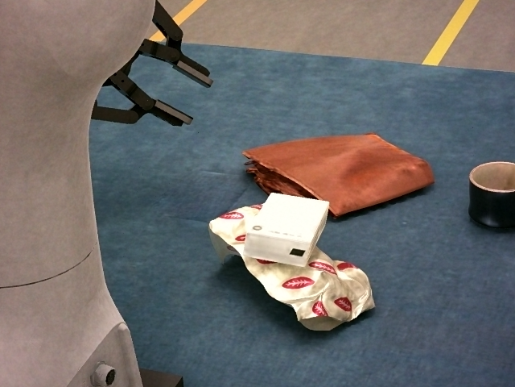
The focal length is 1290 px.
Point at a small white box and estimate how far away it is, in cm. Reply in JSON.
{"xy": [300, 225], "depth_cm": 103.9}
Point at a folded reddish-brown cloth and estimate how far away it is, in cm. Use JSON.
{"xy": [388, 168], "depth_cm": 120.5}
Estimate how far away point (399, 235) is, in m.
1.146
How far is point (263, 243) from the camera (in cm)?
102.8
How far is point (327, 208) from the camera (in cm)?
106.9
